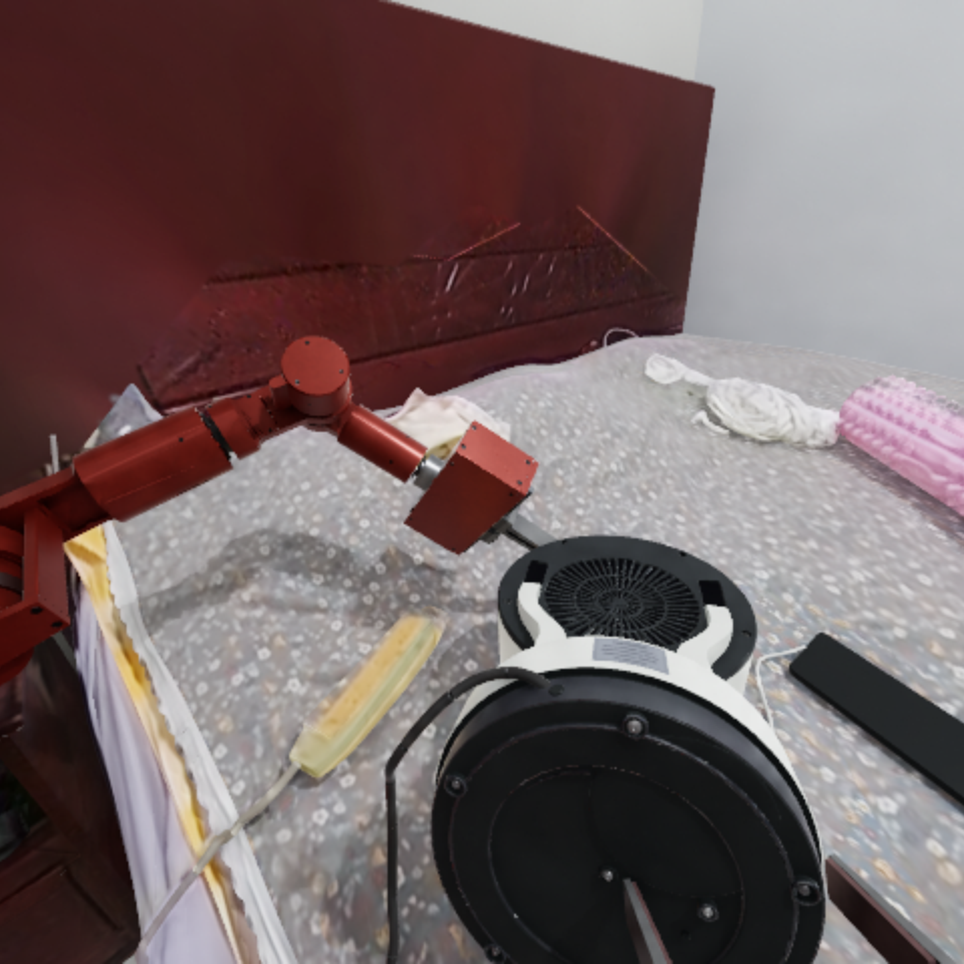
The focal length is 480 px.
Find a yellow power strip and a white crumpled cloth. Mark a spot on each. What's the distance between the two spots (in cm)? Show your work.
Yellow power strip: at (344, 719), depth ≈ 41.8 cm
White crumpled cloth: at (732, 394), depth ≈ 95.3 cm
Offset in the image plane ≈ 71.1 cm
Depth offset = 95.3 - 41.8 = 53.5 cm
Total distance = sqrt(offset in the image plane^2 + depth offset^2) = sqrt(71.1^2 + 53.5^2) = 89.0 cm
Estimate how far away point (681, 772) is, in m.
0.217
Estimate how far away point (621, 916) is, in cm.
24.1
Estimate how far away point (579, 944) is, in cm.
25.0
